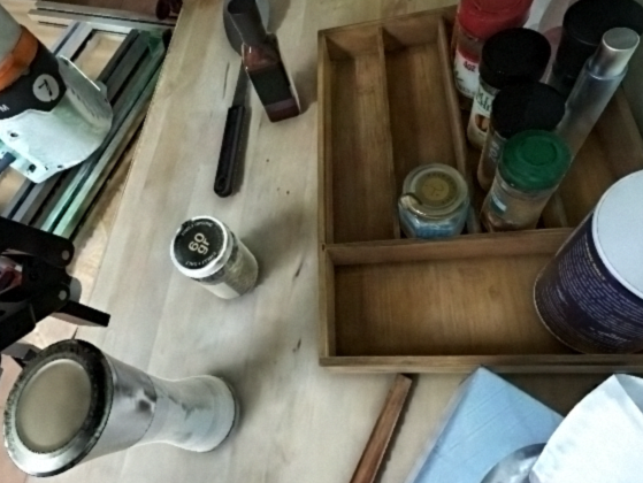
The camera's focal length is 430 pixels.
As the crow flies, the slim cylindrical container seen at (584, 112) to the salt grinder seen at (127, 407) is 0.36 meters.
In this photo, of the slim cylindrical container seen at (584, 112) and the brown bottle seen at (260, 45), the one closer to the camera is the slim cylindrical container.
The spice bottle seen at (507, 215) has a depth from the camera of 0.34 meters.
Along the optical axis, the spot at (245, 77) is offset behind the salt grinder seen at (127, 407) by 0.30 meters.
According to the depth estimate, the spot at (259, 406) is 0.39 meters from the camera.
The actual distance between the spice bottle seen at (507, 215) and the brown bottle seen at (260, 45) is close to 0.27 meters.
